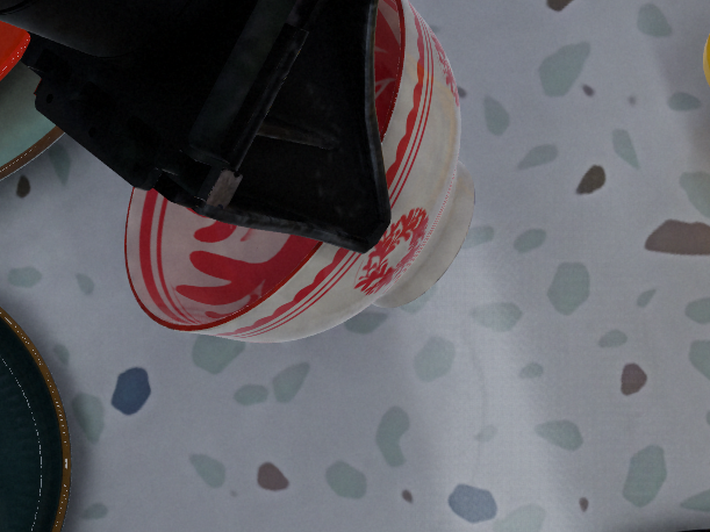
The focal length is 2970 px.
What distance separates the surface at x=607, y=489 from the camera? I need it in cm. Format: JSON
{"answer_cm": 93.7}
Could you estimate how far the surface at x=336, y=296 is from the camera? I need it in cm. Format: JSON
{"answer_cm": 78.3}
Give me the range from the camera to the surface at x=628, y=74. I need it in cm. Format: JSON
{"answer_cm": 97.8}
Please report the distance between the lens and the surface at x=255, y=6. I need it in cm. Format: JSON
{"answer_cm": 66.7}
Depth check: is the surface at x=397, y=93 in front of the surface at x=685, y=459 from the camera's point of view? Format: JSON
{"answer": true}
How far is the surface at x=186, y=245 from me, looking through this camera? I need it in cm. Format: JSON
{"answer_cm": 85.0}
